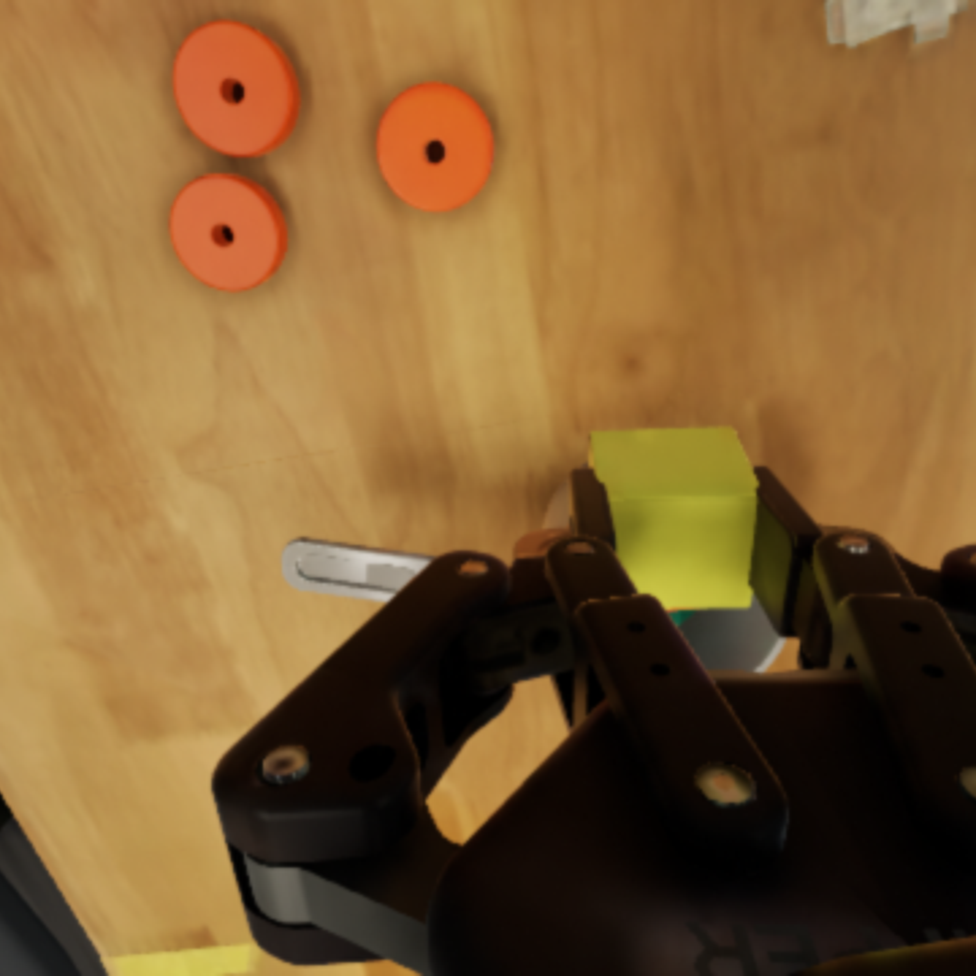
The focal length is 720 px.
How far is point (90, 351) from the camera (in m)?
0.27
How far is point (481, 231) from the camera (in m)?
0.25
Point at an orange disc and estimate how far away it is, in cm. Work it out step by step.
Pixel: (261, 58)
Opposite edges: (192, 132), (279, 46)
Size in the image = √((279 − 192)² + (132 − 46)²) = 122 px
Real size ≈ 3.8 cm
Distance = focal length × real size ÷ size in the image = 720 × 3.8 ÷ 122 = 22.4 cm
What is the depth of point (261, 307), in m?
0.26
